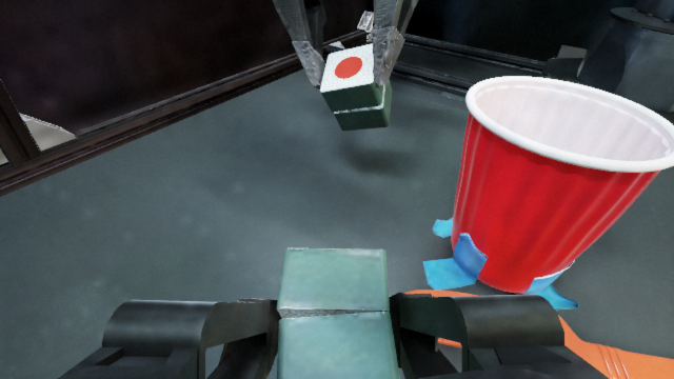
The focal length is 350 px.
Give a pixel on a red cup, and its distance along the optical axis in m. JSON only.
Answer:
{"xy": [514, 157], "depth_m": 0.162}

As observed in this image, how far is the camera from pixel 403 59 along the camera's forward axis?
606 millimetres

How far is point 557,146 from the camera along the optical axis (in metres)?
0.228

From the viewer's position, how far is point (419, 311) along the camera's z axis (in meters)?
0.097

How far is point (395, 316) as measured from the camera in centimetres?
12.1

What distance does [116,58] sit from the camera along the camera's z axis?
324 millimetres

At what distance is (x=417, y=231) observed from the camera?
263 millimetres

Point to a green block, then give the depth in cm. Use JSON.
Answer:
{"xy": [344, 274], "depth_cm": 12.0}

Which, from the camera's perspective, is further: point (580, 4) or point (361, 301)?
point (580, 4)

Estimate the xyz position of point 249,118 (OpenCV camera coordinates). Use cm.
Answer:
(-10.0, -8.1, 39.4)

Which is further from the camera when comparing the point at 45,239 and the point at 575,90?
the point at 45,239

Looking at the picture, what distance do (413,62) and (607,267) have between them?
1.472 feet

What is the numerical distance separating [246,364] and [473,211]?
146 millimetres

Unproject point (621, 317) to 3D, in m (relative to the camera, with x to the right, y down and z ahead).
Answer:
(0.176, 0.079, 0.213)

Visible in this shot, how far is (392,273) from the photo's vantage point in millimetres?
230

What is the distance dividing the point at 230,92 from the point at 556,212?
1.260 ft

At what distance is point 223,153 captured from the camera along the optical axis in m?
0.334

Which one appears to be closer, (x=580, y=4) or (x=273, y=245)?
(x=273, y=245)

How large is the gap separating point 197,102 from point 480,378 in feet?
1.351
